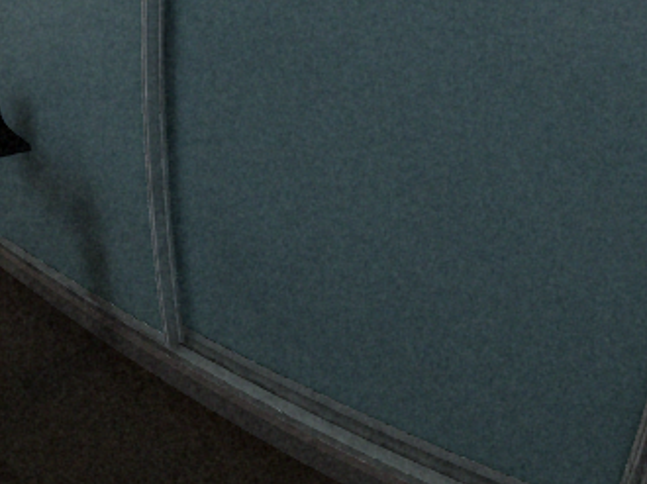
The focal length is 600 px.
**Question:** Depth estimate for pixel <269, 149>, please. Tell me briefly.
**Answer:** About 733 millimetres from the camera.

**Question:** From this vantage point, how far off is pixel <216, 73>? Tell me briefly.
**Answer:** Roughly 761 millimetres.

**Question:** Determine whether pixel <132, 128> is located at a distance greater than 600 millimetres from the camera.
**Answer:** Yes

